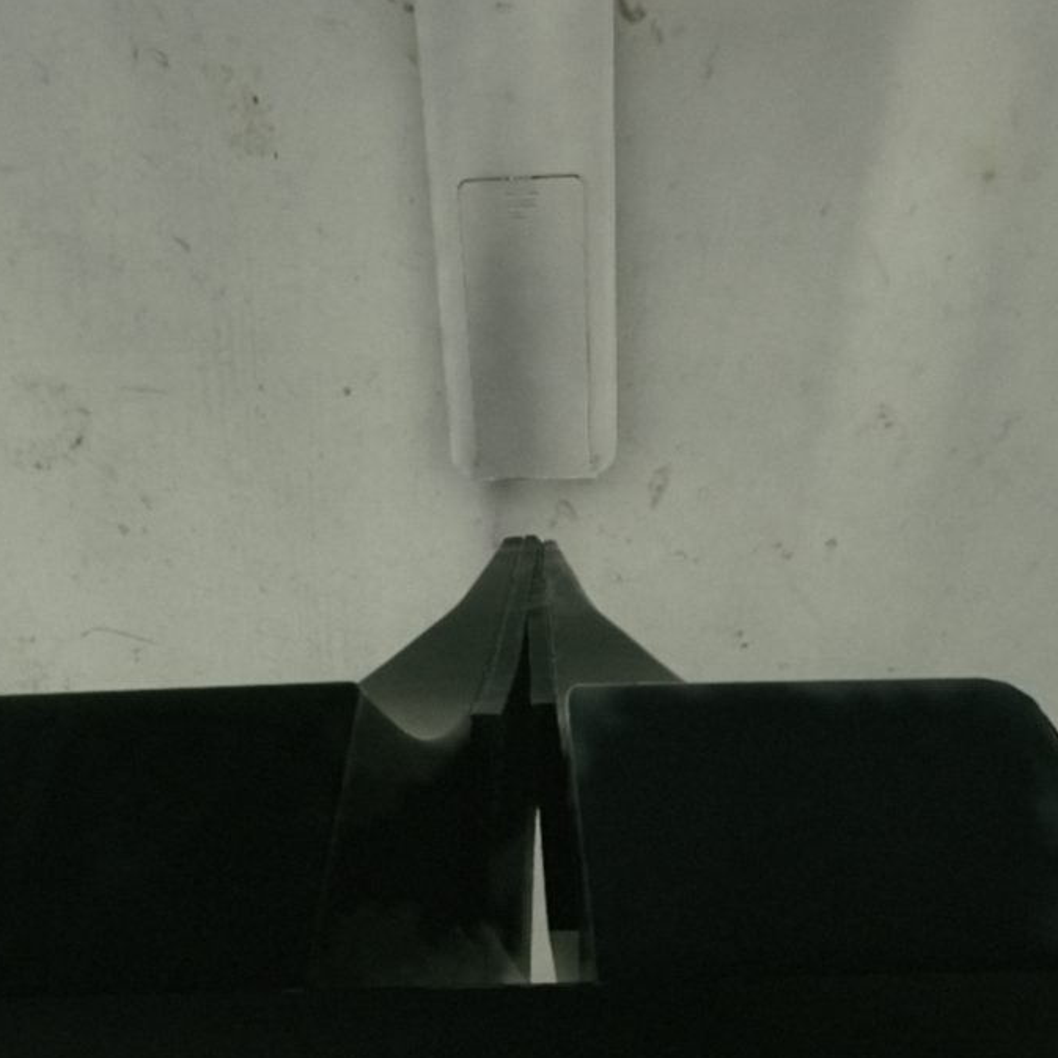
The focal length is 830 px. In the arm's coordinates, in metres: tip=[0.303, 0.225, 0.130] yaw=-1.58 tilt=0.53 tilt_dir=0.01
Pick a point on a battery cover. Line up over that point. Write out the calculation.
Battery cover: at (544, 384)
Spot straight below the gripper: (533, 465)
Gap right in the image: about 0.004 m
Gap up in the image: about 0.018 m
Image right, in the arm's axes = (cos(yaw), sin(yaw)) = (cos(-1.58), sin(-1.58)) = (-0.009, -1.000)
Image up, in the arm's axes = (-sin(yaw), cos(yaw)) = (1.000, -0.009)
Move = gap right * image right + gap up * image up = 0.004 * (-0.009, -1.000) + 0.018 * (1.000, -0.009) = (0.018, -0.004) m
Target = tip + move = (0.303, 0.225) + (0.018, -0.004) = (0.321, 0.221) m
Length of the move = sqrt(0.018^2 + (-0.004)^2) = 0.018 m
Lined up already (within 0.02 m)? 0.018 < 0.02, so yes
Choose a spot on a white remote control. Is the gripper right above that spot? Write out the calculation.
White remote control: at (525, 107)
Spot straight below the gripper: (533, 465)
Gap right in the image: about 0.002 m
Gap up in the image: about 0.070 m
Image right, in the arm's axes = (cos(yaw), sin(yaw)) = (cos(-1.58), sin(-1.58)) = (-0.009, -1.000)
Image up, in the arm's axes = (-sin(yaw), cos(yaw)) = (1.000, -0.009)
Move = gap right * image right + gap up * image up = 0.002 * (-0.009, -1.000) + 0.070 * (1.000, -0.009) = (0.070, -0.003) m
Target = tip + move = (0.303, 0.225) + (0.070, -0.003) = (0.373, 0.222) m
Length of the move = sqrt(0.070^2 + (-0.003)^2) = 0.070 m
Lined up (within 0.02 m)? 0.070 >= 0.02, so no
